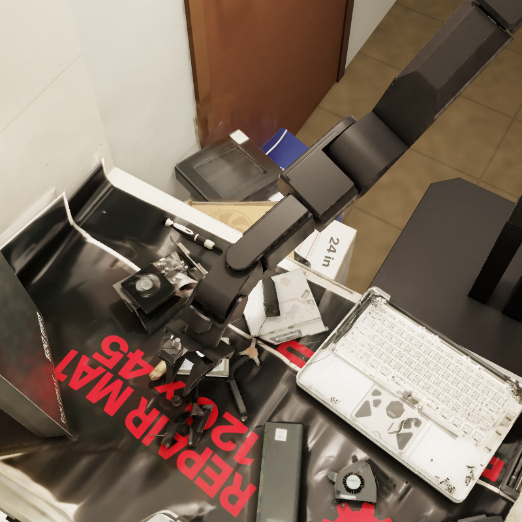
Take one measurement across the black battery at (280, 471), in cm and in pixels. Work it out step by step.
Physical size ≈ 6.2 cm
Opposite edges: (261, 470), (300, 473)
Apparent size = √((300 - 261)² + (473 - 470)²) = 39 px
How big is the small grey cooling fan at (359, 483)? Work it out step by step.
Physical size ≈ 6.5 cm
Opposite edges: (335, 492), (374, 479)
Apparent size = √((374 - 335)² + (492 - 479)²) = 41 px
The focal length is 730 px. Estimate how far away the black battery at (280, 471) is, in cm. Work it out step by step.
Distance = focal length × physical size / apparent size = 730 × 6.2 / 39 = 116.1 cm
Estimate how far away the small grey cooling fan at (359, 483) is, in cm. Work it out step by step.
Distance = focal length × physical size / apparent size = 730 × 6.5 / 41 = 115.7 cm
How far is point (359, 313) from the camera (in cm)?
127.2
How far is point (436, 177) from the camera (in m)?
2.363
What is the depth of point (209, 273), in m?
1.107
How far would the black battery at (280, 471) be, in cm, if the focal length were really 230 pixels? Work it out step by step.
Distance = focal length × physical size / apparent size = 230 × 6.2 / 39 = 36.6 cm
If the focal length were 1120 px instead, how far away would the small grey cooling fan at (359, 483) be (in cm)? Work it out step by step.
Distance = focal length × physical size / apparent size = 1120 × 6.5 / 41 = 177.6 cm
